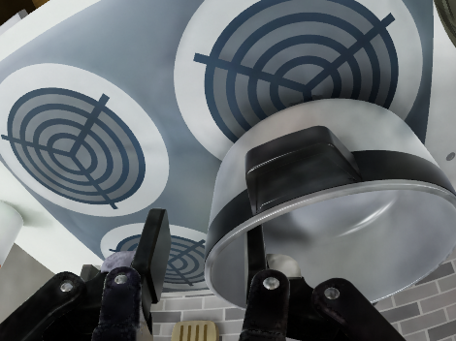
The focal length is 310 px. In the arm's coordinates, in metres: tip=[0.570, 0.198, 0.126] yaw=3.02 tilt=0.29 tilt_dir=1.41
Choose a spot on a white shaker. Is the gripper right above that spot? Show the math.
White shaker: pixel (1, 227)
Spot straight below the gripper: (210, 162)
Offset right in the picture ≈ -0.164 m
Offset up in the picture ≈ -0.051 m
Picture right, in the arm's axes = (cos(yaw), sin(yaw)) = (cos(3.02), sin(3.02)) = (-0.993, 0.121)
Picture up, in the arm's axes = (-sin(yaw), cos(yaw)) = (-0.121, -0.993)
Move = offset right * picture right + offset up * picture up = -0.164 * (-0.993, 0.121) + (-0.051) * (-0.121, -0.993) = (0.169, 0.031) m
New position = tip + move = (0.570, 0.198) + (0.169, 0.031) = (0.739, 0.229) m
Length of the move = sqrt(0.169^2 + 0.031^2) = 0.172 m
Lined up (within 0.02 m)? 0.172 >= 0.02, so no
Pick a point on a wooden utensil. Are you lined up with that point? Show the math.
Wooden utensil: pixel (195, 339)
Spot straight below the gripper: (210, 162)
Offset right in the picture ≈ -0.021 m
Offset up in the picture ≈ -0.180 m
Picture right, in the arm's axes = (cos(yaw), sin(yaw)) = (cos(3.02), sin(3.02)) = (-0.993, 0.121)
Picture up, in the arm's axes = (-sin(yaw), cos(yaw)) = (-0.121, -0.993)
Move = offset right * picture right + offset up * picture up = -0.021 * (-0.993, 0.121) + (-0.180) * (-0.121, -0.993) = (0.043, 0.176) m
New position = tip + move = (0.570, 0.198) + (0.043, 0.176) = (0.613, 0.374) m
Length of the move = sqrt(0.043^2 + 0.176^2) = 0.181 m
Lined up (within 0.02 m)? 0.181 >= 0.02, so no
